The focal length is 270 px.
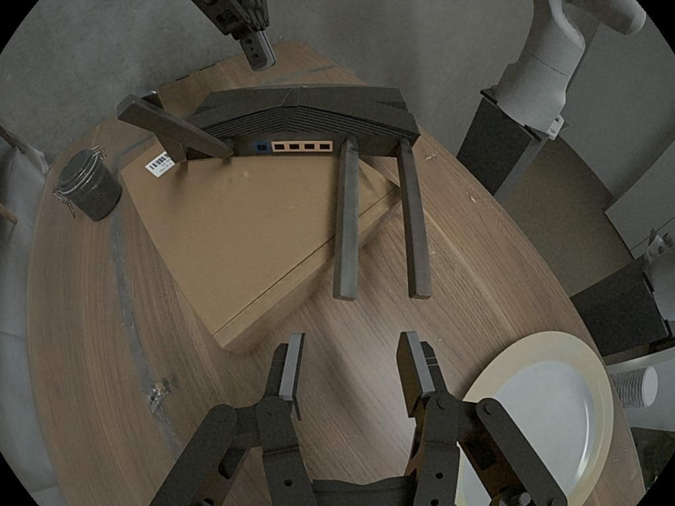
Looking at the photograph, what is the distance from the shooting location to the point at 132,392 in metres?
0.201

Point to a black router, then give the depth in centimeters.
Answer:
(291, 113), 24.5 centimeters

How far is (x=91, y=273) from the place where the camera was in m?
0.259

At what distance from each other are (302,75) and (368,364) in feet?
1.681

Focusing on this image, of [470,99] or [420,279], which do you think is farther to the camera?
[470,99]

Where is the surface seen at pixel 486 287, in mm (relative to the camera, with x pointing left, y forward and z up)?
(-163, 262, -38)

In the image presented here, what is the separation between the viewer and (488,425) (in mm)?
72

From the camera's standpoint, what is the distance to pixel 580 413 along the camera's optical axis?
18.5cm

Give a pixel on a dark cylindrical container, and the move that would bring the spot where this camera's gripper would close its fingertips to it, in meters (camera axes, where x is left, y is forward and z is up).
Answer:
[100,200], offset (0.345, 0.151, 0.122)

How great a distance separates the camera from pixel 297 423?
0.666ft

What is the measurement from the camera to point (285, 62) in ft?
1.585

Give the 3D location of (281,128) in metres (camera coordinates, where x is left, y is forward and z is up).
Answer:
(0.054, 0.235, 0.119)

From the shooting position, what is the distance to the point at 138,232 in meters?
0.287

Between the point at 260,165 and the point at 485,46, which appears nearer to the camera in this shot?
the point at 260,165

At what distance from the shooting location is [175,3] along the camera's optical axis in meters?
0.323

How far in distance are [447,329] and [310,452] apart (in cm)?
17.3

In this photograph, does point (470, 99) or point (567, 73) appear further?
point (470, 99)

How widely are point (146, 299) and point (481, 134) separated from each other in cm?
68.0

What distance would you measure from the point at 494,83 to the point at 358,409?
1.578 metres
